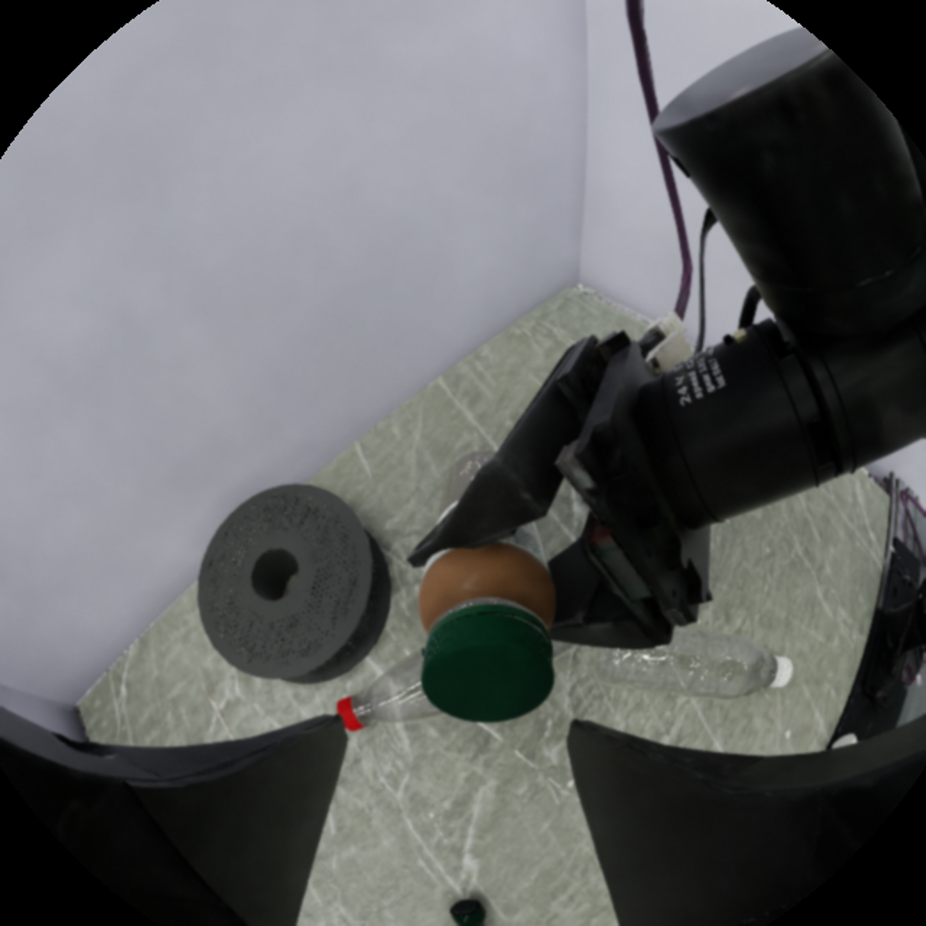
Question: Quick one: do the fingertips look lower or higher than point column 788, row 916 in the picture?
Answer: higher

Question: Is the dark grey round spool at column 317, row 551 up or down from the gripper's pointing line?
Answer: down

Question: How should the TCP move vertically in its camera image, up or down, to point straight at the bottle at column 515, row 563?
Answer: up

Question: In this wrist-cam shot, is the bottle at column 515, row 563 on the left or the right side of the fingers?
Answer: right

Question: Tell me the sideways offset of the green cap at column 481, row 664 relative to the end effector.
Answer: right 0.6 cm

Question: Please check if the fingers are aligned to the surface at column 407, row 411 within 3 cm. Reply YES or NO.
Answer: NO

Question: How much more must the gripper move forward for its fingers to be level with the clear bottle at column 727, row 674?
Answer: about 11.1 cm

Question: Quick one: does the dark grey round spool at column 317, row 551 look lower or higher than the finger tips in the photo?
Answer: higher

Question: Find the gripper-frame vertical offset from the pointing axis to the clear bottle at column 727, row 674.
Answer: down 14.5 cm

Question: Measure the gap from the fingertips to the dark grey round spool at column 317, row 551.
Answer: about 27.9 cm

